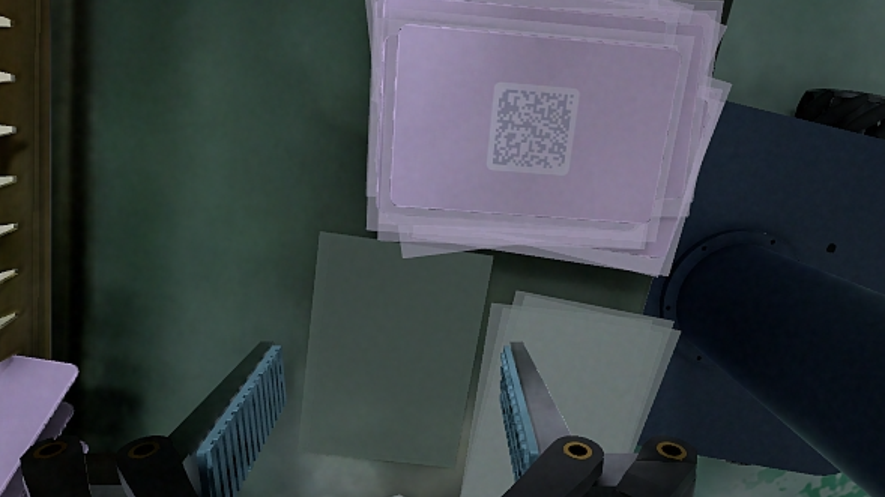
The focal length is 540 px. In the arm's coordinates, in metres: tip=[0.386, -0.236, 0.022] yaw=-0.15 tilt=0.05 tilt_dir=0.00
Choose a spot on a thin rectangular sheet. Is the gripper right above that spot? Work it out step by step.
Thin rectangular sheet: pixel (394, 371)
Going straight down, the gripper lands at: (395, 348)
Offset right in the image ≈ 0.000 m
Offset up in the image ≈ -0.010 m
Image right, in the arm's axes = (cos(yaw), sin(yaw)) = (cos(-0.15), sin(-0.15)) = (0.989, -0.149)
Image up, in the arm's axes = (-sin(yaw), cos(yaw)) = (0.149, 0.989)
Move = offset right · image right + offset up · image up = 0.000 · (0.989, -0.149) + (-0.010) · (0.149, 0.989) = (-0.001, -0.010) m
Goal = tip + move = (0.386, -0.236) + (-0.001, -0.010) = (0.385, -0.246) m
Distance to move = √((-0.001)² + (-0.010)²) = 0.010 m
Lined up (within 0.02 m)? 0.010 < 0.02, so yes
